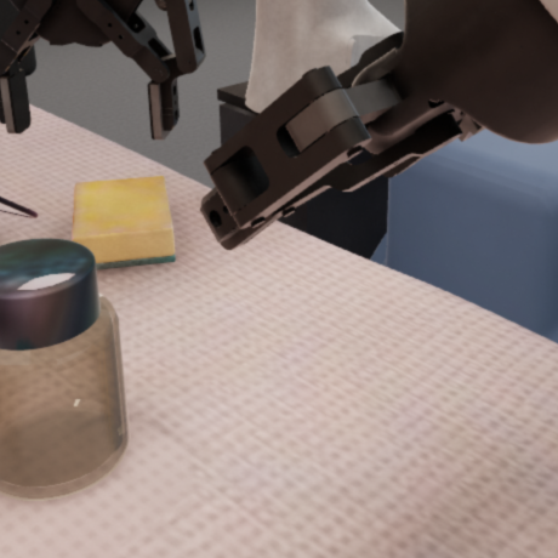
Taking depth into account, the spot at (x=198, y=332) and the yellow sponge at (x=130, y=214) are 0.136m apart.
The depth gap between the spot at (x=339, y=175) and the farther yellow sponge at (x=130, y=214) is 0.401m.
Along the camera's viewing axis, the jar at (x=60, y=447) is 0.462m out.
Of the spot at (x=39, y=260) and the spot at (x=513, y=29), the one with the larger depth is the spot at (x=39, y=260).
The spot at (x=516, y=134) sits 0.261m from the camera.
The distance from the spot at (x=513, y=29) to the jar at (x=60, y=447) is 0.317m.
The spot at (x=198, y=332) sits deeper in the scene than the spot at (x=409, y=546), by 0.167m.
